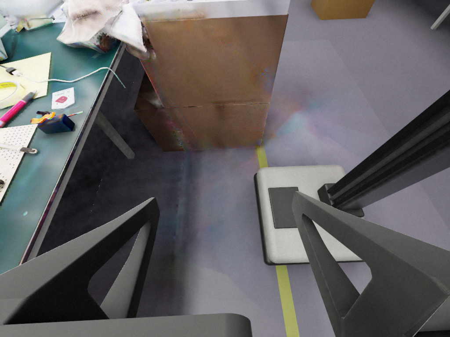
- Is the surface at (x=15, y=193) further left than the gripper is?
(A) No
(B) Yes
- B
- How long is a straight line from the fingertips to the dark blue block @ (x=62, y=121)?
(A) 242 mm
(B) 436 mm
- B
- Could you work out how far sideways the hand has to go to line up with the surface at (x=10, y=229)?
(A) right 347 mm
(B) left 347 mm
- B
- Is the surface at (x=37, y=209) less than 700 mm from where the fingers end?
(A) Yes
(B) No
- A
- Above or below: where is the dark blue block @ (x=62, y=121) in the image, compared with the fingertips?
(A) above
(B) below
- A
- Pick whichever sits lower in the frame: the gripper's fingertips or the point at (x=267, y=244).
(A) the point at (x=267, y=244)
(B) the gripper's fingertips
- A
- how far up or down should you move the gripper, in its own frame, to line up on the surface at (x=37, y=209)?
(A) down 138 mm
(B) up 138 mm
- A
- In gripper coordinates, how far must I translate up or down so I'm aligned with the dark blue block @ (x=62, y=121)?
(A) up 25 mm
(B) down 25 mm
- B
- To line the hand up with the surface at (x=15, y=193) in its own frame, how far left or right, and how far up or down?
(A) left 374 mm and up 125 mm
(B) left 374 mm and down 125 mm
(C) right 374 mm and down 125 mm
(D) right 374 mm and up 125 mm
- B
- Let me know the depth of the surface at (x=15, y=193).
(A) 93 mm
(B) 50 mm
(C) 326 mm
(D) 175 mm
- C
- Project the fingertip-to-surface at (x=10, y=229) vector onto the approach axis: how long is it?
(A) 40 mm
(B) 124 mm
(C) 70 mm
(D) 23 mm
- B
